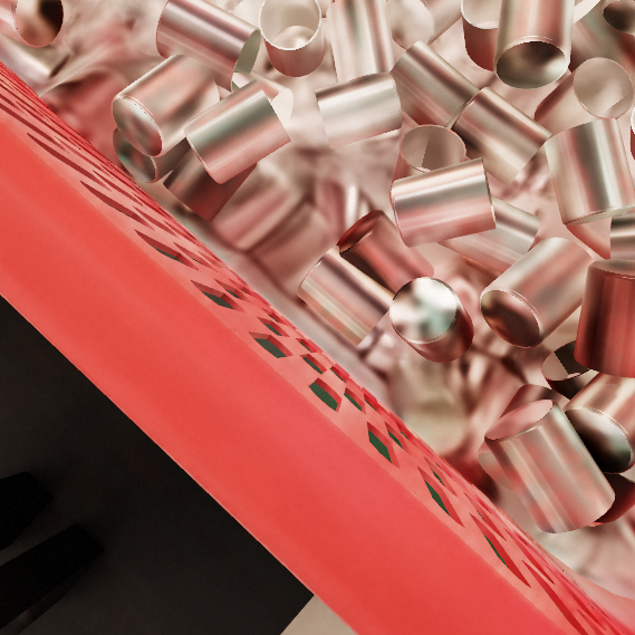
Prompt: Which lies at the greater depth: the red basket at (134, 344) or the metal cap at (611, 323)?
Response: The metal cap, it's more distant.

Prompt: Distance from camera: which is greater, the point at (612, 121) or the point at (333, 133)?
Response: The point at (333, 133) is the farther one.

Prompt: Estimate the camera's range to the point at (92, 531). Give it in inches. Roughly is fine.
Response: 28 inches from the camera.

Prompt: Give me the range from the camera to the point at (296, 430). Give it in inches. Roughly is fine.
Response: The camera is 3 inches from the point at (296, 430).

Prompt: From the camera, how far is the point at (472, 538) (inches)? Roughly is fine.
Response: I'd estimate 3 inches.

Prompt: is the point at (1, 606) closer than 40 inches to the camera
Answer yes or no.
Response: Yes

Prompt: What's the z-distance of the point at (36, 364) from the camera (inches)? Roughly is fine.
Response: The point at (36, 364) sits about 29 inches away.

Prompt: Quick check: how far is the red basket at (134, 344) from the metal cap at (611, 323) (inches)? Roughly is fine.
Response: Roughly 6 inches in a straight line.

